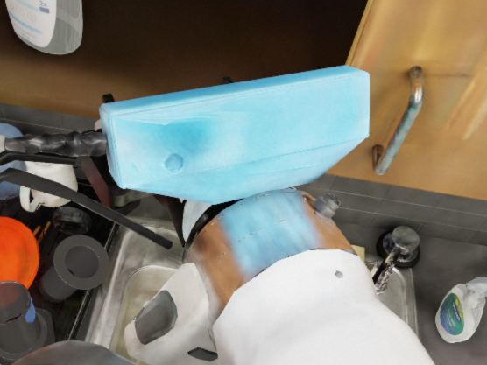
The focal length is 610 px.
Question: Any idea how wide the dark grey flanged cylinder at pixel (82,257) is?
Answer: 0.074 meters

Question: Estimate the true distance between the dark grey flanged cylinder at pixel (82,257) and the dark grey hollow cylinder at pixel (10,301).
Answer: 0.119 meters

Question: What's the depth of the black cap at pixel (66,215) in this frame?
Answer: 0.989 meters

